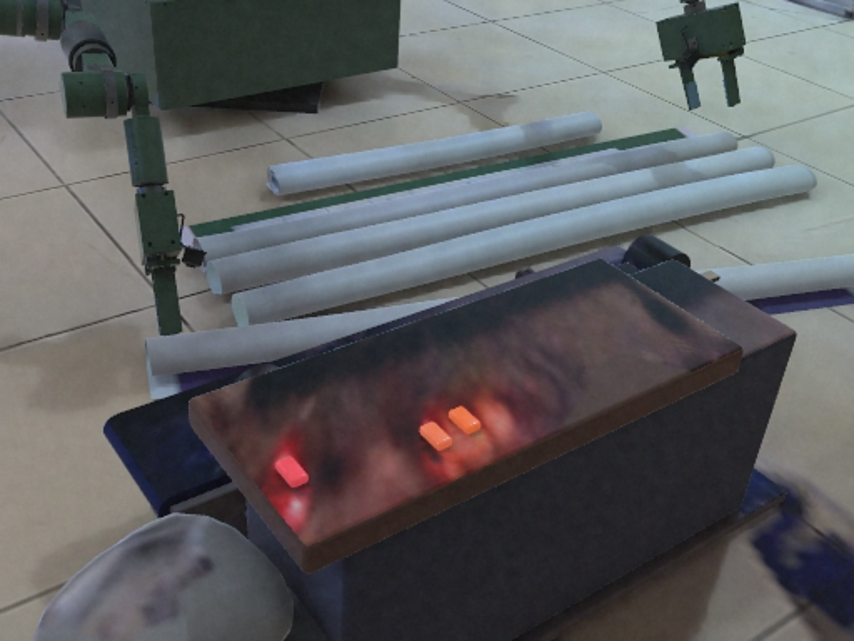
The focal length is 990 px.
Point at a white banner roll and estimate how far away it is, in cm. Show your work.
Location: (451, 259)
Endpoints: (519, 222), (527, 256)
Size in pixels = sqrt((527 - 519)^2 + (256 - 222)^2) = 35 px
Actual size ≈ 5.5 cm
Depth = focal length * actual size / size in pixels = 990 * 5.5 / 35 = 155.6 cm
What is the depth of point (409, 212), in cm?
154.4
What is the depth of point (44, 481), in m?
1.047
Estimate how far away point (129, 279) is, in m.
1.388
